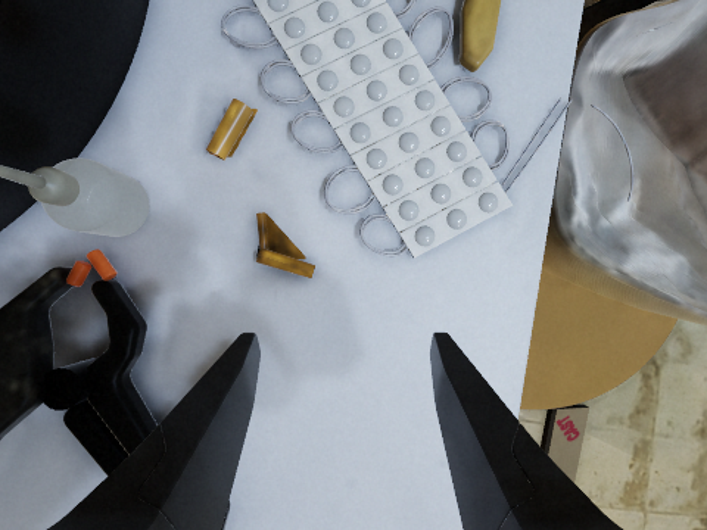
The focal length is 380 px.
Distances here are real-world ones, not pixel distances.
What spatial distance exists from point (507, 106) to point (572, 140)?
152 mm

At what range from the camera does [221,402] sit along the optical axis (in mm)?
89

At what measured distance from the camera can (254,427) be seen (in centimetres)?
25.6

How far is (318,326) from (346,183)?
99 mm

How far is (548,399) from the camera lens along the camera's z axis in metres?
1.010

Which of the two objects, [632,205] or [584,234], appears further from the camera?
[632,205]

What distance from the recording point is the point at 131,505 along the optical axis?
68 mm

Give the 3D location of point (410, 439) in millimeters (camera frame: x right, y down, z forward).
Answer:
(39, 119, 262)

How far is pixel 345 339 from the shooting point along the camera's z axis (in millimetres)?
260

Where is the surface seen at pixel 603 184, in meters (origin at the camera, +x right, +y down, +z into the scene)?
(0.287, -0.092, 0.438)

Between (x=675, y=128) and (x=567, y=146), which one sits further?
(x=675, y=128)

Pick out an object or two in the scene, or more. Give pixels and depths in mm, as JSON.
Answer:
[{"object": "black spring clamp", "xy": [30, 383], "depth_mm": 212}, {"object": "white glue bottle", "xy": [121, 198], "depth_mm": 218}, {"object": "white domed sheet", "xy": [399, 92], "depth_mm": 260}, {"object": "wooden paint brush", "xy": [479, 16], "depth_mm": 256}, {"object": "shiny golden-brown curl", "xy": [234, 115], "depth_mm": 244}]

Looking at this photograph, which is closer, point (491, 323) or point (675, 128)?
point (491, 323)

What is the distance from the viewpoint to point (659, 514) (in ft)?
3.462

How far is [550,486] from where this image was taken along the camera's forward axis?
0.070 metres

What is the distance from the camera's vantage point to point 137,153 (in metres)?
0.254

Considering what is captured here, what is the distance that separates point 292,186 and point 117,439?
0.627 ft

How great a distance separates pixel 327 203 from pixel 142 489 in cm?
20.0
